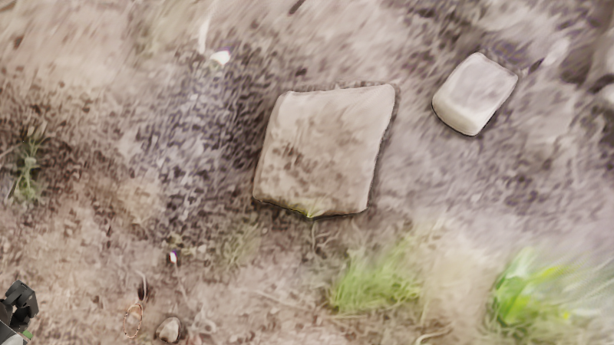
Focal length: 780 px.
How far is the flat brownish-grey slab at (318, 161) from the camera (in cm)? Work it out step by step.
Real span ~ 24.8 cm
Edge pixels: (304, 218), (337, 89)
Span in the image = sqrt((337 - 304)**2 + (218 - 89)**2) = 133 px
Depth = focal length * real span / span in the image = 780 * 24.8 / 133 = 145.4 cm
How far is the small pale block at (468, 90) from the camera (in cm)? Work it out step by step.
Real span ~ 11.3 cm
Edge pixels: (448, 75), (496, 111)
Span in the image = sqrt((496 - 448)**2 + (111 - 75)**2) = 60 px
Depth = focal length * real span / span in the image = 780 * 11.3 / 60 = 146.9 cm
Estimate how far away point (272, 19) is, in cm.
161.4
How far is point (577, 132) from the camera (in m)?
1.433
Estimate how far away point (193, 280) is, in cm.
133.7
